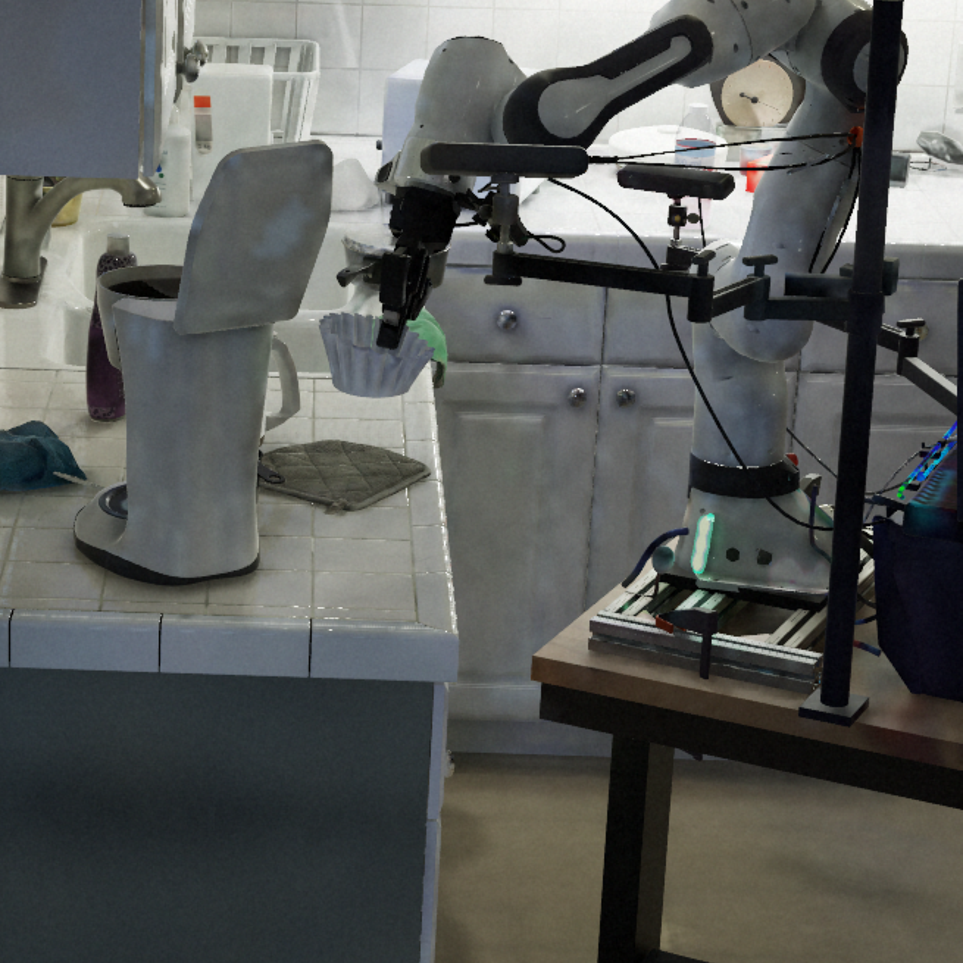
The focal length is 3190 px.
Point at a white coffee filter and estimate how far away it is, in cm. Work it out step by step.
Pixel: (347, 369)
Endpoints: (326, 351), (427, 362)
Apparent span = sqrt((427 - 326)**2 + (362 - 351)**2) = 102 px
Actual span ~ 10.9 cm
Depth = focal length * actual span / apparent span = 3190 * 10.9 / 102 = 340.9 cm
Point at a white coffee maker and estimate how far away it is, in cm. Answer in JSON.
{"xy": [205, 403], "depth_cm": 334.5}
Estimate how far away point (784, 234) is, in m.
3.692
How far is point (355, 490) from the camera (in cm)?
370.1
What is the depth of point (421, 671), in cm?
330.7
